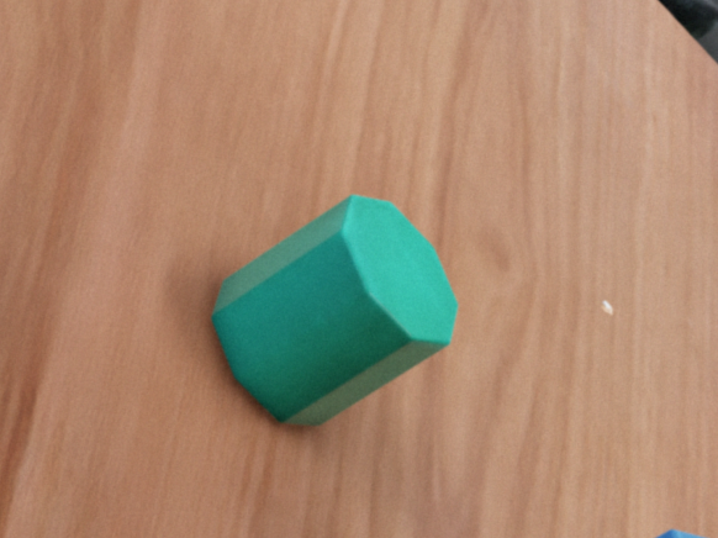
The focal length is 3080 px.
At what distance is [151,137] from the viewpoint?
2.325 feet

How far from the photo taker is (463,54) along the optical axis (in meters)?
0.869

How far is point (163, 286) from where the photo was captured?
67.9cm

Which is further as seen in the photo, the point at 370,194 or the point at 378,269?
the point at 370,194

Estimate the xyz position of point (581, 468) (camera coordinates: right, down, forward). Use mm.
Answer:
(57, 51, 793)

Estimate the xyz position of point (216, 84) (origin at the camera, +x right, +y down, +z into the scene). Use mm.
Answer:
(-35, -45, 746)

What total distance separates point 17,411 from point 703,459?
0.964ft

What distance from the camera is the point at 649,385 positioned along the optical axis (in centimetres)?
85.2

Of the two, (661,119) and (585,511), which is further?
(661,119)

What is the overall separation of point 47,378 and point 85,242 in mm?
47

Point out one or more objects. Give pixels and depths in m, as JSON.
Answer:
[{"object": "green octagonal block", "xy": [364, 311], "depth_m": 0.666}]

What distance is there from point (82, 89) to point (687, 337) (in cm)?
25.7

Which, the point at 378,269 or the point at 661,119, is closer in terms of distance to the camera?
the point at 378,269

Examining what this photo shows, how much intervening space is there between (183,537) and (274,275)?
0.232ft

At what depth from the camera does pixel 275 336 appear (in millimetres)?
675

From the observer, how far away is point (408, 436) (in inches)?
28.78

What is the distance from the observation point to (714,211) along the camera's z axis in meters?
0.956

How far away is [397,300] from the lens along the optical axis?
2.201ft
